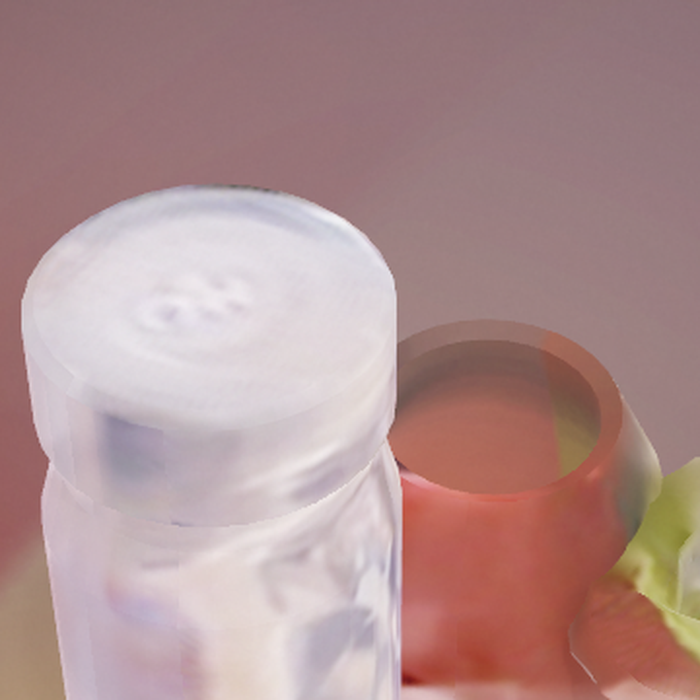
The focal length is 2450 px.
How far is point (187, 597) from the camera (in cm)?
54.8
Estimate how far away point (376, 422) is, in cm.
54.3
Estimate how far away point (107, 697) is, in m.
0.582
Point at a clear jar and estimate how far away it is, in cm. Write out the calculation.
Location: (224, 594)
Edges: (46, 560), (402, 532)
Apparent size = √((402 - 46)² + (560 - 532)²) = 357 px
Physical size ≈ 8.3 cm
Distance from the camera = focal length × physical size / apparent size = 2450 × 8.3 / 357 = 57.0 cm
